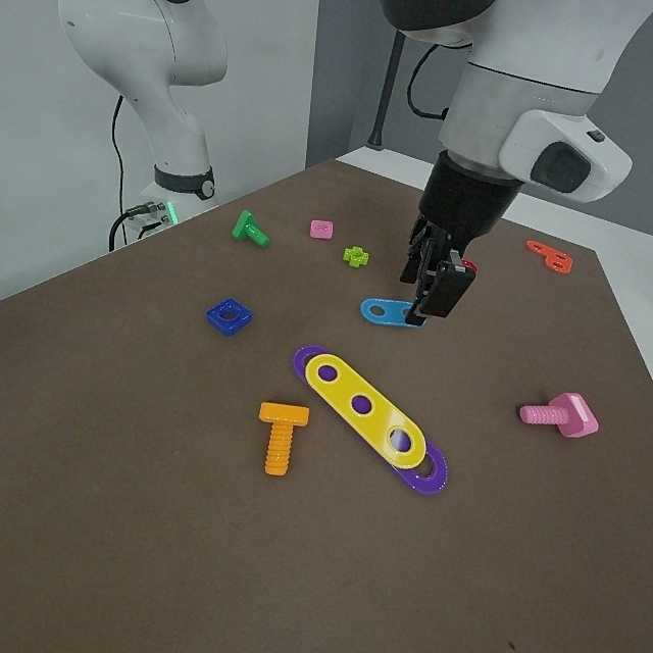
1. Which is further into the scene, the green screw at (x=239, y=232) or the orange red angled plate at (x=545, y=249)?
the orange red angled plate
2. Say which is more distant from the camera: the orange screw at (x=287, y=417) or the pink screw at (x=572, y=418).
the pink screw
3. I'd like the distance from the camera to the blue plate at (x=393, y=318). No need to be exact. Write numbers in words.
thirty-nine centimetres
